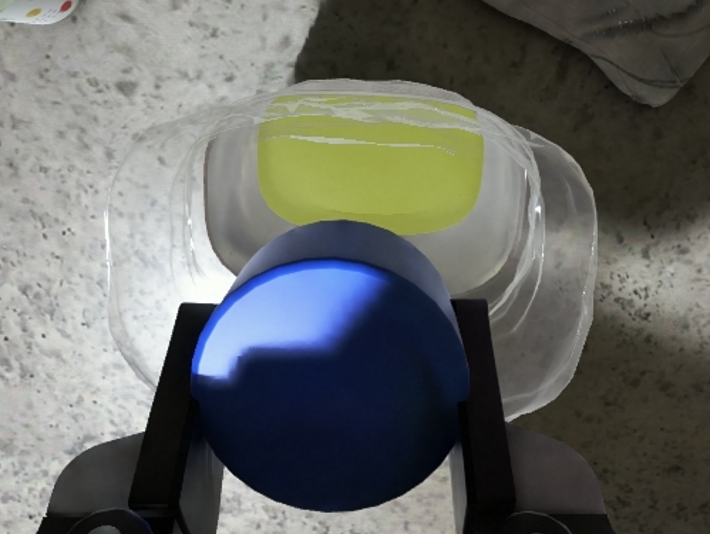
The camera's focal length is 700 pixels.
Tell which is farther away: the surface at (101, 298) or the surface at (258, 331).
The surface at (101, 298)
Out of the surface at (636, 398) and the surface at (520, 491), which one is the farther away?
The surface at (636, 398)
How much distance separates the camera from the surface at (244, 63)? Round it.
0.38 meters
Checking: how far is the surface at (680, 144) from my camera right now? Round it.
0.39 meters
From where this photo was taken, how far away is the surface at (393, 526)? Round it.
0.47 meters
